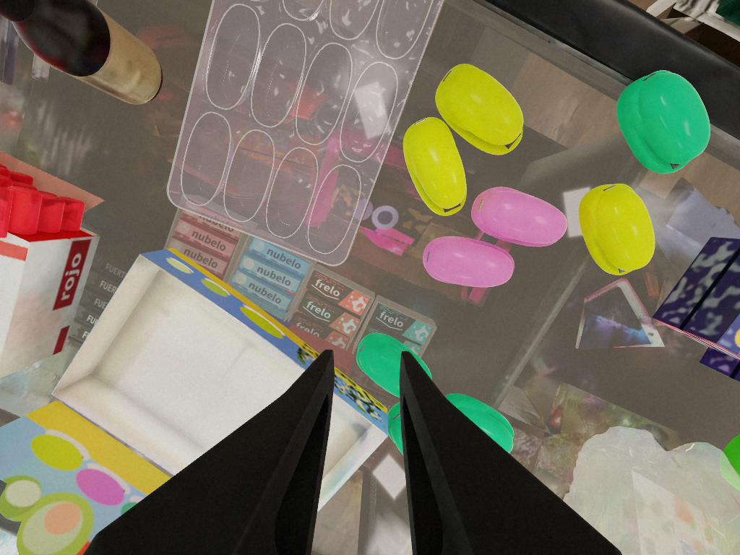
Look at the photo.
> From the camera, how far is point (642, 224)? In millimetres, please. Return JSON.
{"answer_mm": 184}
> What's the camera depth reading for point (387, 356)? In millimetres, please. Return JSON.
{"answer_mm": 208}
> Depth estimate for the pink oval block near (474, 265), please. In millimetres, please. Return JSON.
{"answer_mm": 192}
